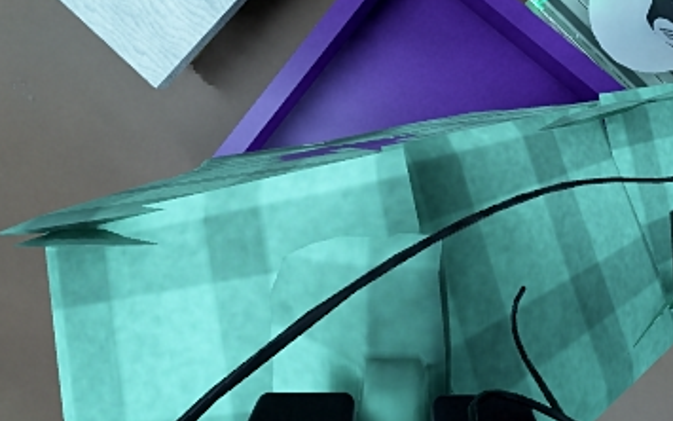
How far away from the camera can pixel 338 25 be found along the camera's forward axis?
432mm

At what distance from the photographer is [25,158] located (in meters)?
0.597

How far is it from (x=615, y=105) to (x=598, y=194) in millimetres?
31

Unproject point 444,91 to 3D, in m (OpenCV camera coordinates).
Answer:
(0.129, -0.139, 0.496)

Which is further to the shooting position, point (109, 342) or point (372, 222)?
point (109, 342)

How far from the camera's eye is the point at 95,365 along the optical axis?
0.397ft

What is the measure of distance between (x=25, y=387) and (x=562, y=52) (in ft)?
2.409

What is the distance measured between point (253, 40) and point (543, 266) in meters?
0.480

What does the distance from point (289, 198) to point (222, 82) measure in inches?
18.91

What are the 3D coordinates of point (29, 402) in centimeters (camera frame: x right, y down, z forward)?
(-35.3, 21.2, 67.5)

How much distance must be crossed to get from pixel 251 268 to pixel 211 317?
0.046 ft

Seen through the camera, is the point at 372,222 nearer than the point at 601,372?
Yes

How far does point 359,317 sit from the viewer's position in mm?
85

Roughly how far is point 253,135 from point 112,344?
0.374 meters

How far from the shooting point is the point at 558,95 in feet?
1.562

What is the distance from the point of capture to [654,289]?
0.447 feet

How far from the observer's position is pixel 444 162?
0.354 ft

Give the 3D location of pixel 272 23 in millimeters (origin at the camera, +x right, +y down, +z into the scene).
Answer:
(-71, -220, 511)

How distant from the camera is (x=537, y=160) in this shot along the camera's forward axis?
0.122 metres

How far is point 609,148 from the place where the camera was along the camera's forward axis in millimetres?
138
